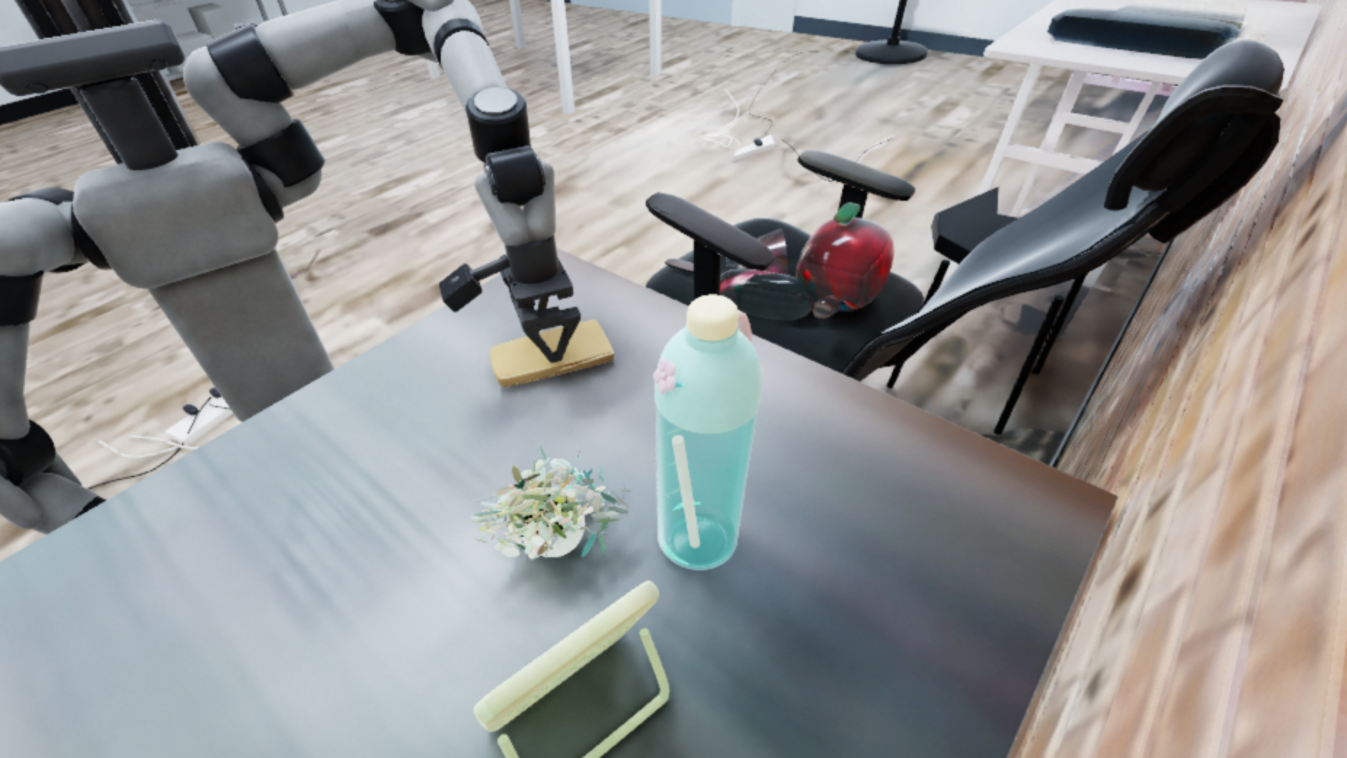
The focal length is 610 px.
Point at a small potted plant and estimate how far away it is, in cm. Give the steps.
Position in the image: (552, 523)
Endpoints: (501, 552), (591, 468)
Apparent span = √((591 − 501)² + (552 − 468)²) = 123 px
Physical span ≈ 12.0 cm
Depth = focal length × physical span ÷ apparent span = 610 × 12.0 ÷ 123 = 59.5 cm
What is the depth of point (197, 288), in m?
0.85
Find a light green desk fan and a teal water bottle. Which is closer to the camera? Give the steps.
Light green desk fan: pixel (554, 662), depth ≈ 36.3 cm
Teal water bottle: pixel (697, 479), depth ≈ 47.5 cm
Compare the depths: 36.3 < 47.5
Closer to the camera: light green desk fan
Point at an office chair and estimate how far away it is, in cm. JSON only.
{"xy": [1077, 224], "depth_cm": 93.8}
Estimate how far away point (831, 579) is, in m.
0.56
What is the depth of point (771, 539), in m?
0.60
